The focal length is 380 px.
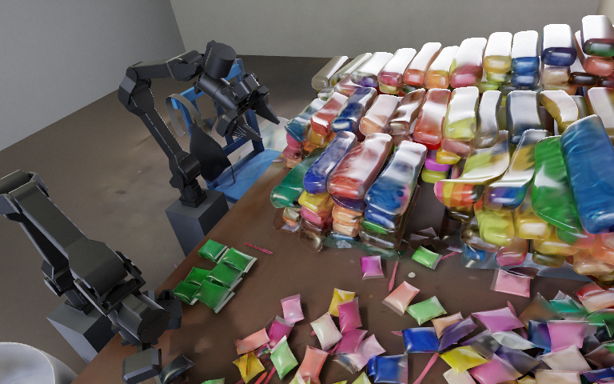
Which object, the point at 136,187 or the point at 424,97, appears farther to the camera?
the point at 136,187

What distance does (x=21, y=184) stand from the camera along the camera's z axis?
68.1 centimetres

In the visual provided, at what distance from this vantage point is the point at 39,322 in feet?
5.687

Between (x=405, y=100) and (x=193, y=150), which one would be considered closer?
(x=405, y=100)

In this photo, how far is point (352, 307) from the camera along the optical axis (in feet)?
2.674

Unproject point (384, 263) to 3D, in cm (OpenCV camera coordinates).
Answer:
(19.0, 17.6, 93.6)

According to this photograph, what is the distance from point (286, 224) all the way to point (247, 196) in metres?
0.234

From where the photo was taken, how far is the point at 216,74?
2.870ft

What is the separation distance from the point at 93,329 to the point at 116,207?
1.639m

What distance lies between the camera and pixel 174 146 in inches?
44.77

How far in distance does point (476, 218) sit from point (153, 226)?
1.843 metres

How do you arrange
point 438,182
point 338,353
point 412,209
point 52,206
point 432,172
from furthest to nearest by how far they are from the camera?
point 432,172, point 412,209, point 438,182, point 338,353, point 52,206

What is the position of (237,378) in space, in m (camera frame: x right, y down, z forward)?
(-0.136, 0.366, 0.750)

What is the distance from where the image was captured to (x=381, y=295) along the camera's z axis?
0.861m

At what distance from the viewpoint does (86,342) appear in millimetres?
913

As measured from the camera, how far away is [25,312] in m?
1.792

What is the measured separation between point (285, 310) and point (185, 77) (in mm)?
595
